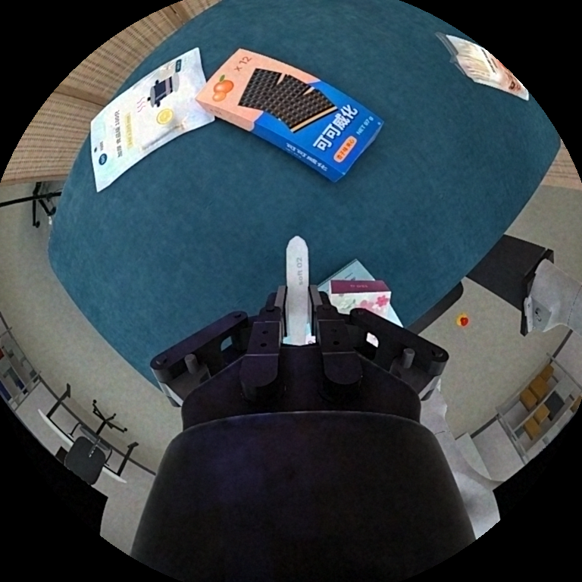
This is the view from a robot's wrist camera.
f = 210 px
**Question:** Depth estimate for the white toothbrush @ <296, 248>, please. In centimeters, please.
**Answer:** 14.2cm.

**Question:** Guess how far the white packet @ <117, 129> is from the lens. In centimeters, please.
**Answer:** Looks like 20.0cm.

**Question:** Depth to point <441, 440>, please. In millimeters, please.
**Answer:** Point <441, 440> sits about 241mm away.

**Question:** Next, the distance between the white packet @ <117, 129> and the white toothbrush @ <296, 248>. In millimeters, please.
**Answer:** I'd say 390mm.

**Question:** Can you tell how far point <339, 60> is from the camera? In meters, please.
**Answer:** Roughly 0.179m from the viewpoint.

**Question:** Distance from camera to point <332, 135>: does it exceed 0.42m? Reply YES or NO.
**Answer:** NO

